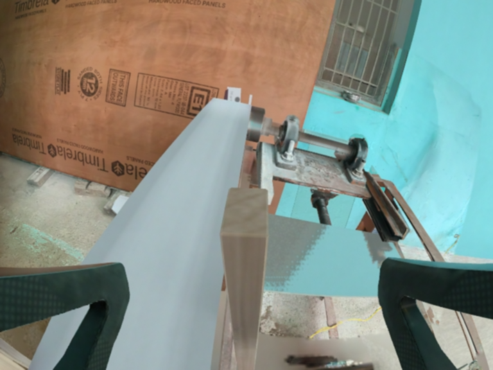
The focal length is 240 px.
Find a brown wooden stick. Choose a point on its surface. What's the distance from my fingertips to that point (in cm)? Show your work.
Where the fingertips would meet: pixel (255, 285), depth ≈ 6.9 cm
Brown wooden stick: pixel (239, 229), depth ≈ 9.9 cm
Ahead = object depth - fingertip depth = 9.9 - 6.9 = 3.0 cm
Right of the fingertips ≈ -0.5 cm
Down from the fingertips ≈ -1.2 cm
Total distance = sqrt(ahead^2 + right^2 + down^2) = sqrt(3.0^2 + (-0.5)^2 + (-1.2)^2) = 3.3 cm
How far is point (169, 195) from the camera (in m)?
0.234
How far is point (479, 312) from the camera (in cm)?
2.7
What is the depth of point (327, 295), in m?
0.328
